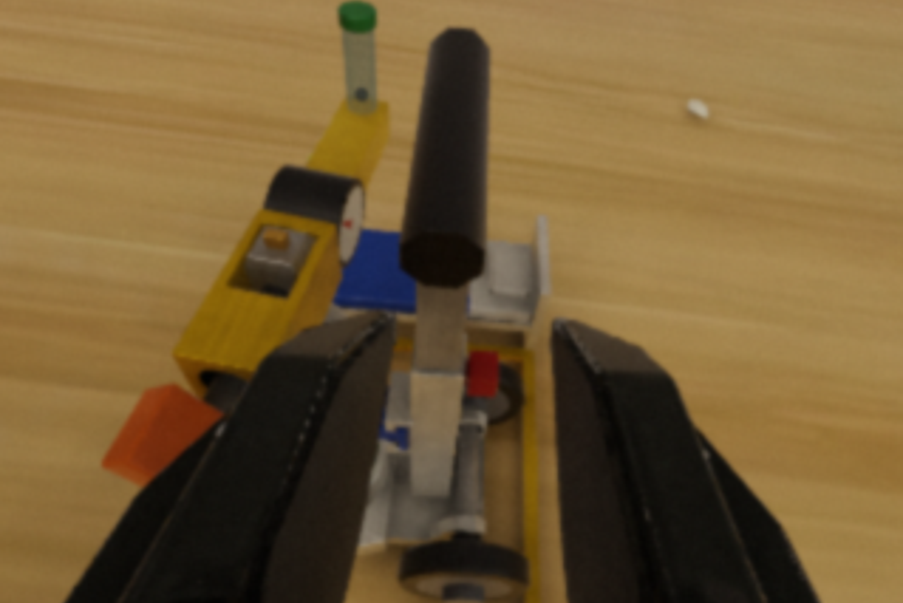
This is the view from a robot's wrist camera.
Query: Estimate the physical length of the handle from the picture. Use centimetres. Roughly is fine. Number only.
Result: 8
Query: distance camera the handle
Use centimetres. Roughly is fine. Number only.
Result: 8
